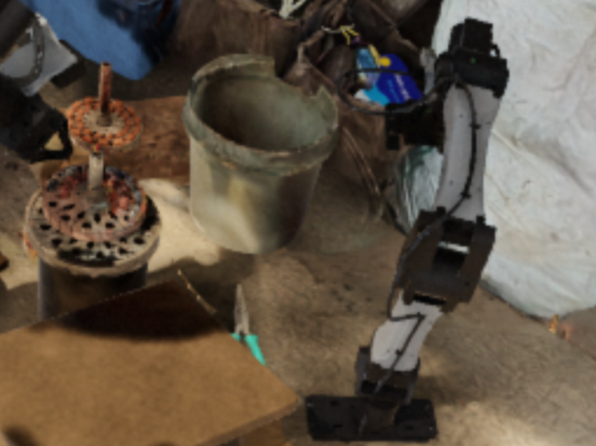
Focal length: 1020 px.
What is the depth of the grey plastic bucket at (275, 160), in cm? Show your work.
True span ≈ 31.7 cm
Opposite edges: (260, 56), (260, 252)
Span in the image = 252 − 56 = 196 px
Distance = focal length × true span / span in the image = 1020 × 31.7 / 196 = 165.0 cm
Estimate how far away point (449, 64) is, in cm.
124.2
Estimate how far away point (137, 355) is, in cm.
116.5
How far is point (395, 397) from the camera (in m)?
1.473
